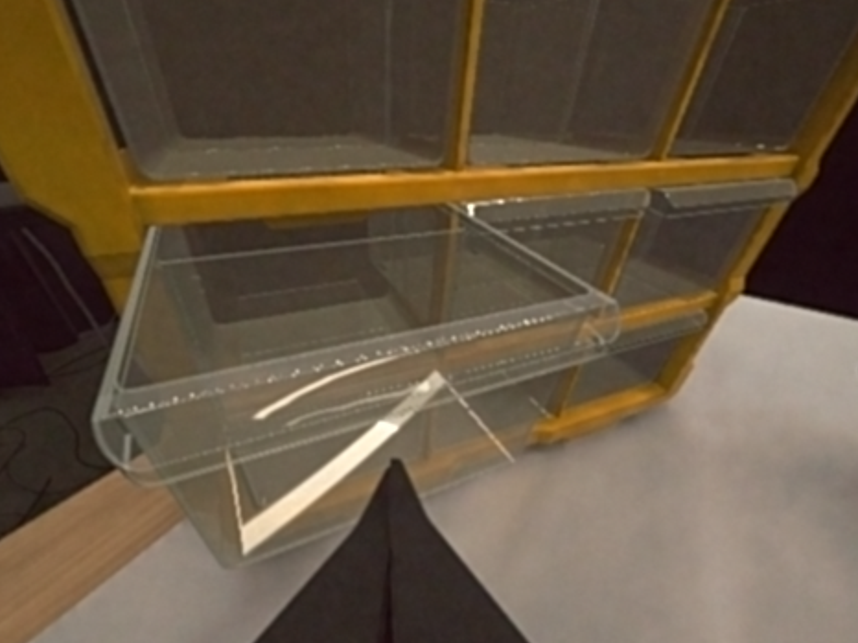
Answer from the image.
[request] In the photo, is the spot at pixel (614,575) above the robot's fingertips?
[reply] No.
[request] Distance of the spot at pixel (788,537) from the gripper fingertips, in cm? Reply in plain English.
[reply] roughly 31.1 cm
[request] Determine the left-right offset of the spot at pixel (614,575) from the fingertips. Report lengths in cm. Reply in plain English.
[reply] From here, 13.4 cm right.
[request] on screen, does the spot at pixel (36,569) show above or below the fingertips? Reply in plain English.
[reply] In the shot, the spot at pixel (36,569) is below the fingertips.
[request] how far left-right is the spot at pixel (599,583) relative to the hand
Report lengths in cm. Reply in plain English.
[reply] 12.3 cm right, roughly.
